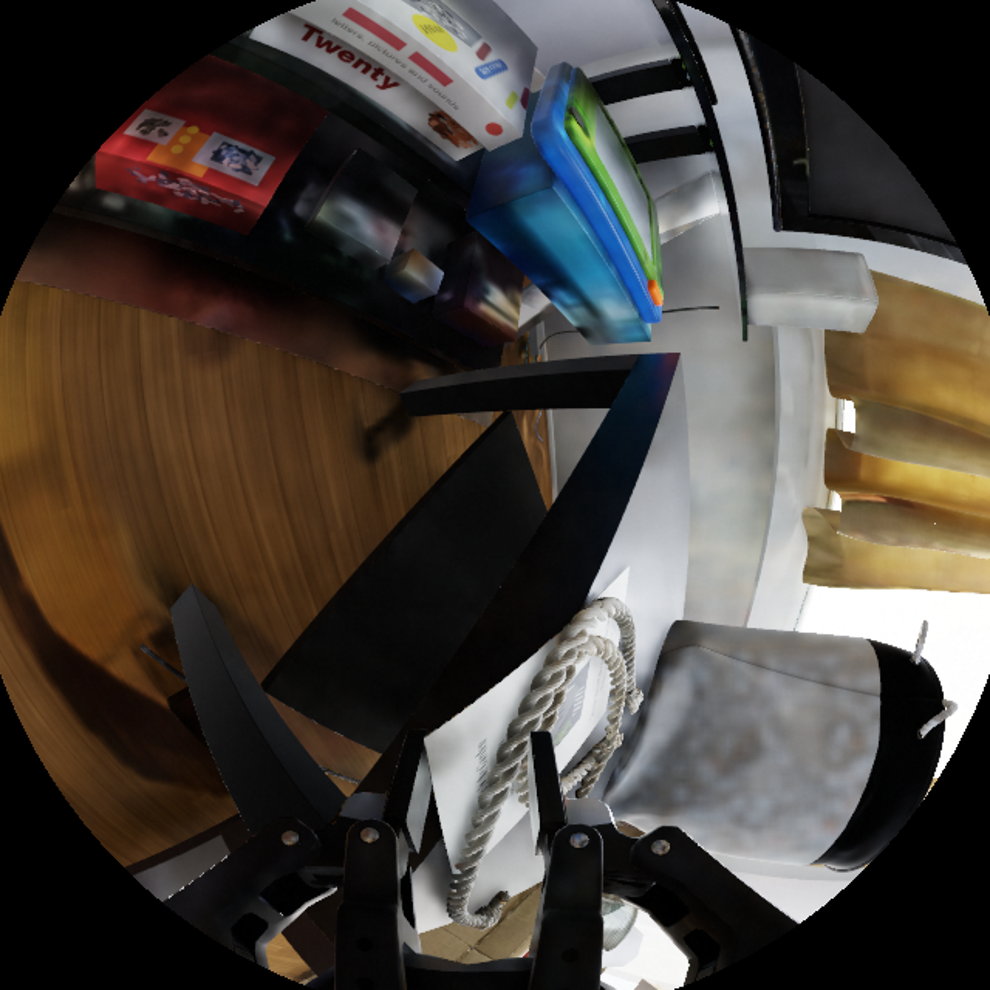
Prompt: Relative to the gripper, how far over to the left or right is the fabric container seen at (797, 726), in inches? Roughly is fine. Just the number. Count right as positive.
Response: 15

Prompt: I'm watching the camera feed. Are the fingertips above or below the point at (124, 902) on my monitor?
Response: above

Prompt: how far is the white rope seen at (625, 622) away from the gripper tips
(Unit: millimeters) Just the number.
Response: 137

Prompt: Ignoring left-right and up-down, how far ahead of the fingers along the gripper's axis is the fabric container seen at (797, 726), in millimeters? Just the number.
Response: 133

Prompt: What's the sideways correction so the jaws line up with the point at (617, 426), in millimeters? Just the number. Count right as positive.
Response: 106

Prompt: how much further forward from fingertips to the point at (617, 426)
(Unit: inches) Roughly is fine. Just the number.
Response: 8

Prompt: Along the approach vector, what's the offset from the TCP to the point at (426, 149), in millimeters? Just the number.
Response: 191

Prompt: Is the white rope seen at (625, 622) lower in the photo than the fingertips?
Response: no

